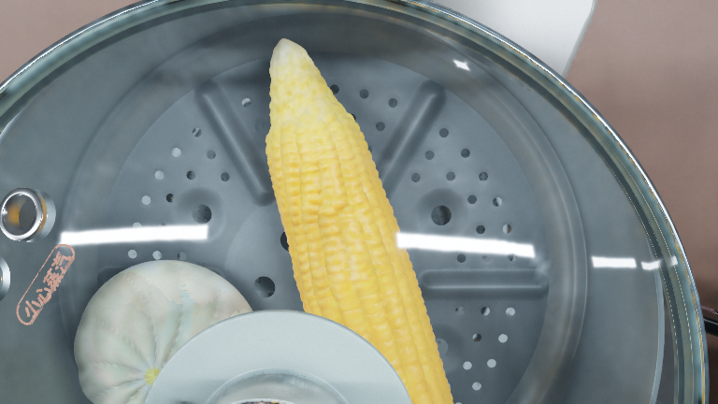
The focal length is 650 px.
how much behind the surface at (579, 103) is the surface at (713, 69)
Say it as you would aloud.
Answer: twenty-three centimetres
how much behind the surface at (18, 306) is the surface at (710, 261)
Say it as you would aloud.
Answer: twenty-six centimetres
how much behind the surface at (660, 204) is the surface at (98, 13)
Say it as you would aloud.
Answer: twenty-three centimetres
Give me the depth of the surface at (24, 54). Say it as you would aloud.
Answer: forty-two centimetres
How far from the surface at (713, 69) is the surface at (710, 261)? Say it as you would aloud.
Answer: twelve centimetres
